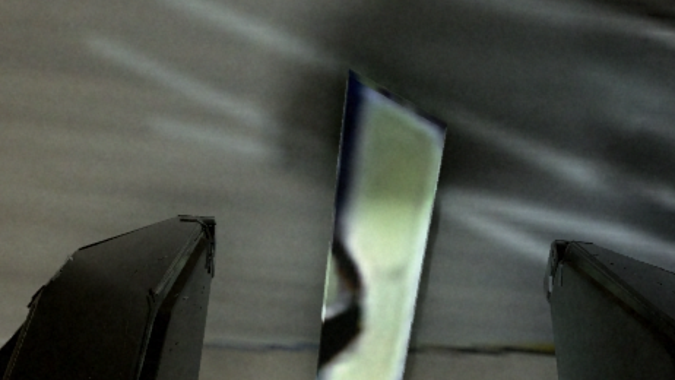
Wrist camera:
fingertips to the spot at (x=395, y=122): 1.2 cm
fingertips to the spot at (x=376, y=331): 2.3 cm
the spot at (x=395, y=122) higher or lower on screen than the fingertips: higher
